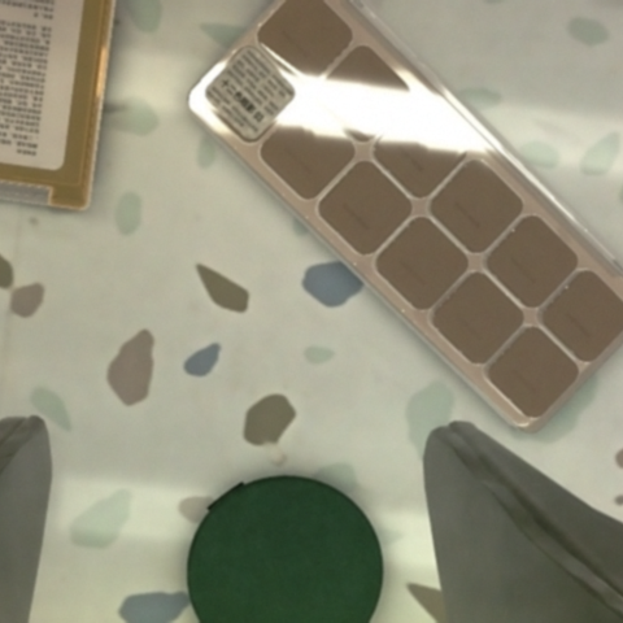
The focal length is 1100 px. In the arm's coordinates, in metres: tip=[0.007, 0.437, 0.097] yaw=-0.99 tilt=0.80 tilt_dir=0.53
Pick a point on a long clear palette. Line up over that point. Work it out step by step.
Long clear palette: pixel (313, 100)
Where the gripper would land: (209, 311)
Offset right in the image ~ 0.027 m
Offset up in the image ~ 0.055 m
Image right, in the arm's axes = (cos(yaw), sin(yaw)) = (cos(-0.99), sin(-0.99)) = (0.549, -0.836)
Image up, in the arm's axes = (-sin(yaw), cos(yaw)) = (0.836, 0.549)
Move = offset right * image right + offset up * image up = 0.027 * (0.549, -0.836) + 0.055 * (0.836, 0.549) = (0.061, 0.008) m
Target = tip + move = (0.007, 0.437) + (0.061, 0.008) = (0.068, 0.445) m
Distance to move = sqrt(0.061**2 + 0.008**2) = 0.062 m
Lined up to begin with (within 0.02 m)? 0.062 >= 0.02, so no
